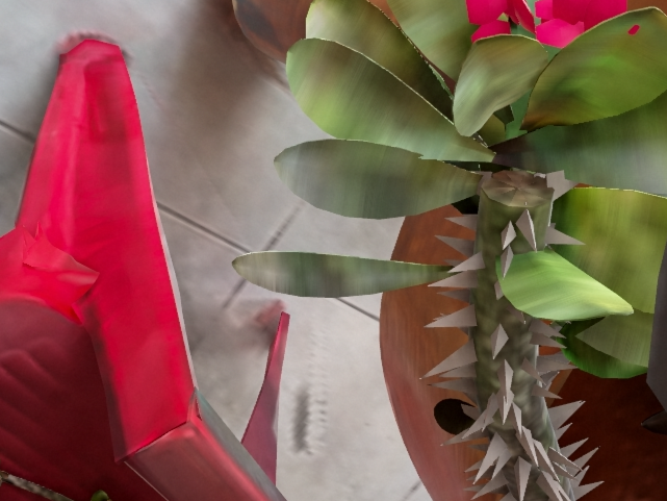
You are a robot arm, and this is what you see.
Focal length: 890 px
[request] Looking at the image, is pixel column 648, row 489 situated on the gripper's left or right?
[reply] From the hand's current position, pixel column 648, row 489 is to the right.
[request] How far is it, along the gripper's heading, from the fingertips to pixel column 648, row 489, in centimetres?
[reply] Counting only the direction the gripper points, pixel column 648, row 489 is ahead of the jaw tips by 13.4 cm.
